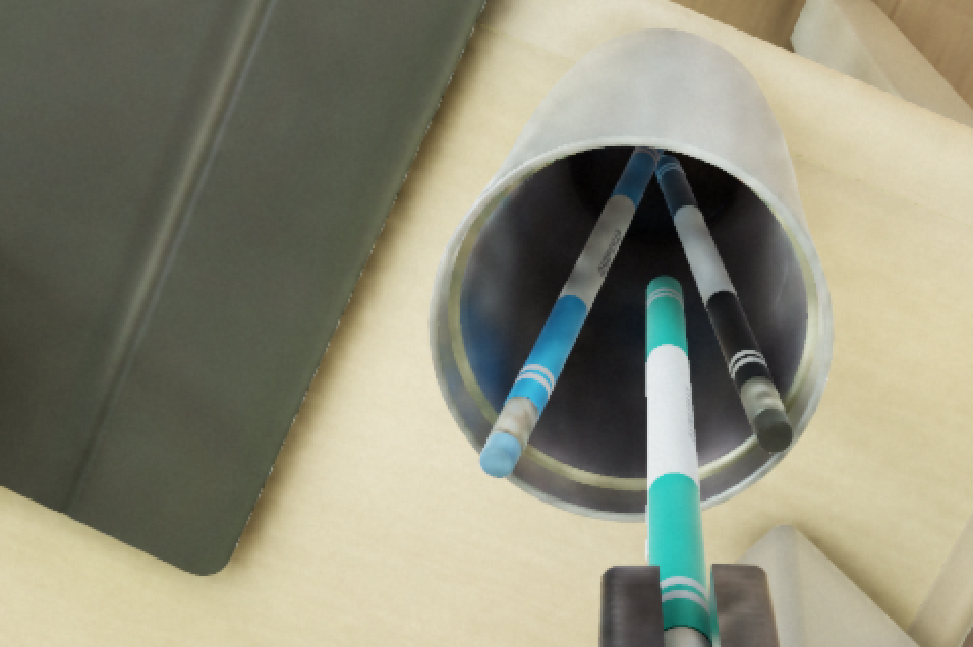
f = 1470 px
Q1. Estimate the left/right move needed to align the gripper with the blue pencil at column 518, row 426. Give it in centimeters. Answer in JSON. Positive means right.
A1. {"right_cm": -3}

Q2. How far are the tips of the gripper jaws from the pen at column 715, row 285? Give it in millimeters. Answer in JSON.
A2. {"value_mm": 173}

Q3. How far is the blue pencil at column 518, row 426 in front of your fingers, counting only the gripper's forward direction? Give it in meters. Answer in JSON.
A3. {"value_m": 0.11}

